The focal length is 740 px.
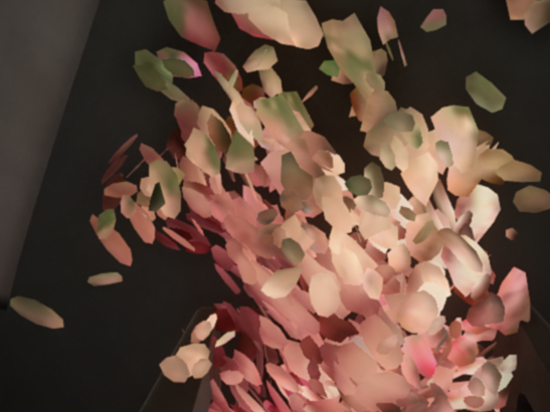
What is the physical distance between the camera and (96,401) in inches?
6.56

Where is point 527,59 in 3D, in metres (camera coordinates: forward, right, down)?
(0.136, 0.047, -0.027)

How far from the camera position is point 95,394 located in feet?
0.545

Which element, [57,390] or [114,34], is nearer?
[114,34]

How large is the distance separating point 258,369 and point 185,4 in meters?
0.067

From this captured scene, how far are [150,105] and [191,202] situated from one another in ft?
0.143

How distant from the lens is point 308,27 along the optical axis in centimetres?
10.4

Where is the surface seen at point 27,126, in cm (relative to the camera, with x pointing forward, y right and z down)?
(14.6, -4.8, -1.6)

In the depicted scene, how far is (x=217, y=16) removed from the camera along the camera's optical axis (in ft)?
0.442

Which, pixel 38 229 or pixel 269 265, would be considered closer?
pixel 269 265

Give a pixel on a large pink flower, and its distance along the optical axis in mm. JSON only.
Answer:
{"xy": [368, 397], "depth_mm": 120}

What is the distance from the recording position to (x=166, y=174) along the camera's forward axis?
9.3 cm

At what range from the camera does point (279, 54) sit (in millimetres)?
137

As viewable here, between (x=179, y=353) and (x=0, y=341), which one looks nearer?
(x=179, y=353)

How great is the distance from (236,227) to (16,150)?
0.061m

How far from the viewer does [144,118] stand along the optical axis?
142 mm

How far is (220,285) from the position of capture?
155mm

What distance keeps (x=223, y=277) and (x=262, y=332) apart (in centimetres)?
1.2
